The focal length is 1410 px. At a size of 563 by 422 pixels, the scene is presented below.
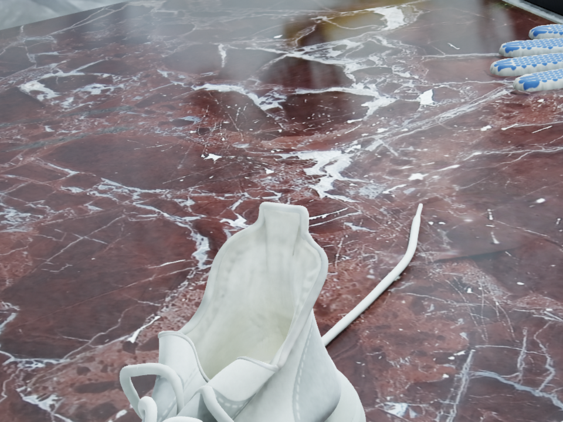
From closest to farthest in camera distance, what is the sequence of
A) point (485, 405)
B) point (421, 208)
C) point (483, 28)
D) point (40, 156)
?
point (485, 405) < point (421, 208) < point (40, 156) < point (483, 28)

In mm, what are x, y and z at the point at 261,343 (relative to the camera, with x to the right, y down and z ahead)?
(-8, 54, 580)

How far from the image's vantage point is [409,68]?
40.08 inches

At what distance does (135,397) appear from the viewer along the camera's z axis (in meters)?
0.558

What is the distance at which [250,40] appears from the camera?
1.123m

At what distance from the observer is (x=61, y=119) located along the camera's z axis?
3.308ft

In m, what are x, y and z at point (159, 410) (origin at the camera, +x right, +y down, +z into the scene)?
(-0.044, 0.073, 0.515)

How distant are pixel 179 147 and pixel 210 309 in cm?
38.8

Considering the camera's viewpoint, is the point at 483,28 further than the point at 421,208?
Yes

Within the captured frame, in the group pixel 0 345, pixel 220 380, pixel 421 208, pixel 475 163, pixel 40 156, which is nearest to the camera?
pixel 220 380

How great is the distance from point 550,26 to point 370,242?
35.2cm

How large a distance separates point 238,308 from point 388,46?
1.784 ft

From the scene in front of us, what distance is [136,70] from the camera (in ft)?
3.572

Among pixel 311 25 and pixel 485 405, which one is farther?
pixel 311 25

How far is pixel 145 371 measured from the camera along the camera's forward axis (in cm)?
52.5

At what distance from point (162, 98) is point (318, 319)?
367mm

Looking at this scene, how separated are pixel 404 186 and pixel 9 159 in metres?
0.280

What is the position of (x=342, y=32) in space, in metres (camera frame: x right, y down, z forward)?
(0.048, -0.141, 1.114)

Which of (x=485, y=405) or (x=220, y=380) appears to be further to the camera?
(x=485, y=405)

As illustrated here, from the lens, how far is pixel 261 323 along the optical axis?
0.572 metres

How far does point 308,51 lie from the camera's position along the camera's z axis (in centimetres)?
108.0

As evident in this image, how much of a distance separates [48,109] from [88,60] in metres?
0.107

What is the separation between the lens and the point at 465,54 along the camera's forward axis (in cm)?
103.2
